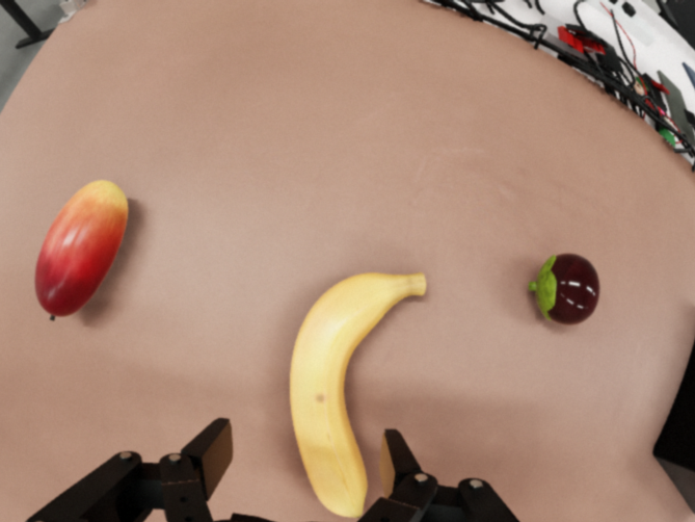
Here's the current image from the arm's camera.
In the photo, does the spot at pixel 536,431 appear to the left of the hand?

no

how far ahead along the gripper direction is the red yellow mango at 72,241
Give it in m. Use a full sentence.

The approach-axis offset between the TCP and the red yellow mango at 72,241 is 0.04 metres.

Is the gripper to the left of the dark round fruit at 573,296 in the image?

yes

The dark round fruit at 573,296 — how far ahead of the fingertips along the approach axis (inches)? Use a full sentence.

Along the gripper's pointing direction, the dark round fruit at 573,296 lies ahead of the fingertips by 2 inches.

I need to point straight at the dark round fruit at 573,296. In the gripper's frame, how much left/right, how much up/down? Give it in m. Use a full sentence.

The alignment correction needed for the dark round fruit at 573,296 in the tool frame is 0.19 metres right and 0.07 metres up.

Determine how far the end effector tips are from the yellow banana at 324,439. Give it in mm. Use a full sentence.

The Euclidean distance from the gripper fingertips to the yellow banana at 324,439 is 59 millimetres.

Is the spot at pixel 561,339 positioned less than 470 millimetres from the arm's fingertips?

yes

